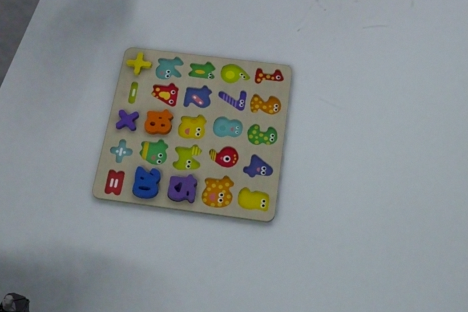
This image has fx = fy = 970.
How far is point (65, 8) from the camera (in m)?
1.372
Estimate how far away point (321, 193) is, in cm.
119.7
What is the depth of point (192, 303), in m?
1.131
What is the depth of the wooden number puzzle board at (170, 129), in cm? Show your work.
True size ≈ 22.8 cm
Edges: (108, 122), (283, 144)
Size in the image = √((283 - 108)² + (144 - 122)²) = 176 px
Distance = focal length × true size / size in the image = 970 × 22.8 / 176 = 125.7 cm
